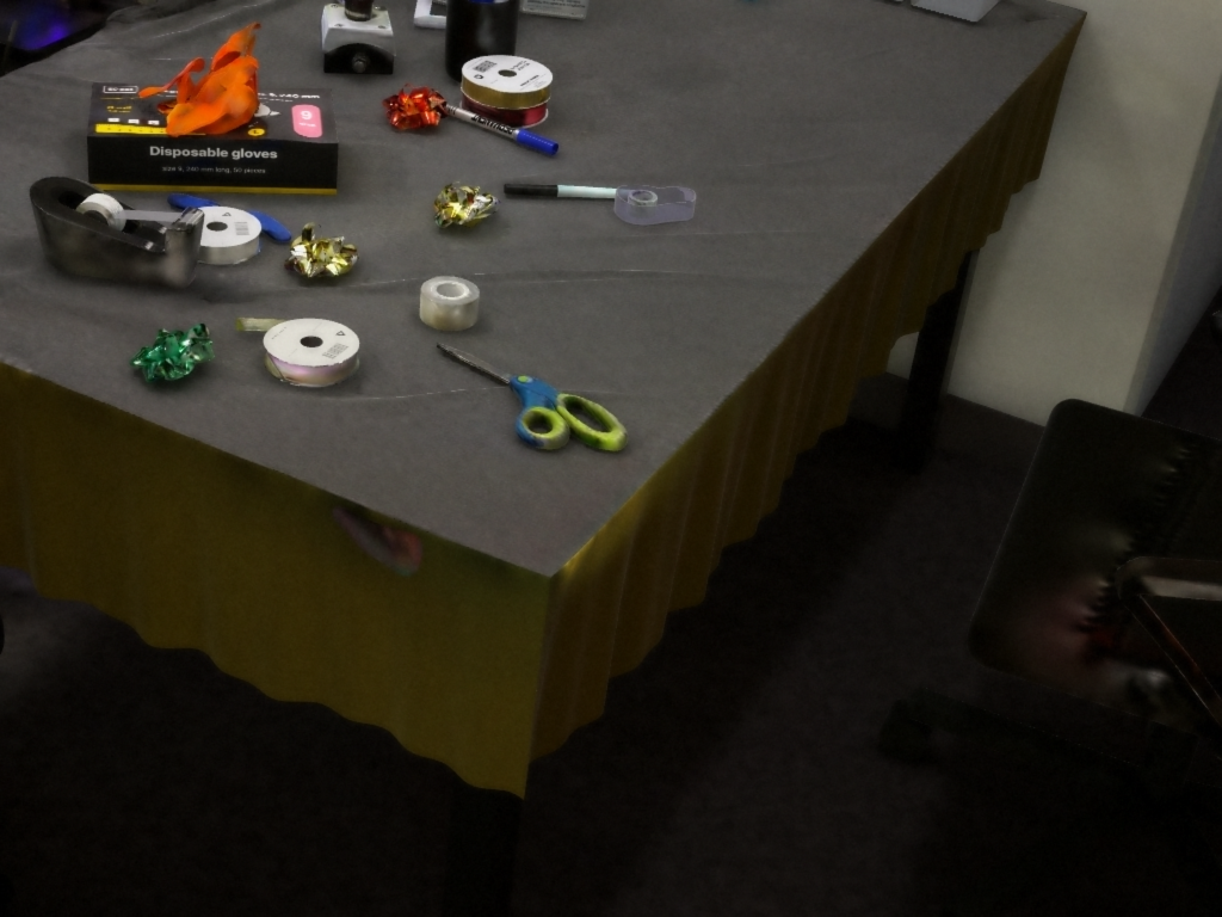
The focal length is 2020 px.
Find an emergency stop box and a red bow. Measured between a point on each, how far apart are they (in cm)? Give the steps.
Emergency stop box: pixel (349, 39), depth ≈ 225.6 cm
Red bow: pixel (417, 108), depth ≈ 217.4 cm
Gap in the image plane ≈ 12.3 cm
Depth gap = 225.6 - 217.4 = 8.2 cm
Total distance = sqrt(gap in the image plane^2 + depth gap^2) = sqrt(12.3^2 + 8.2^2) = 14.8 cm
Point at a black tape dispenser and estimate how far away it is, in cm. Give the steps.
Location: (112, 250)
Edges: (34, 219), (200, 246)
Size in pixels = sqrt((200 - 34)^2 + (246 - 219)^2) = 168 px
True size ≈ 14.9 cm
Distance from the camera = focal length * true size / size in pixels = 2020 * 14.9 / 168 = 179.2 cm
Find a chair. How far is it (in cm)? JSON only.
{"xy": [1092, 607], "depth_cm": 201.6}
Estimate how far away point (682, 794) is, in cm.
240.9
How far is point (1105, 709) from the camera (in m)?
2.626
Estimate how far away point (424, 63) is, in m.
2.331
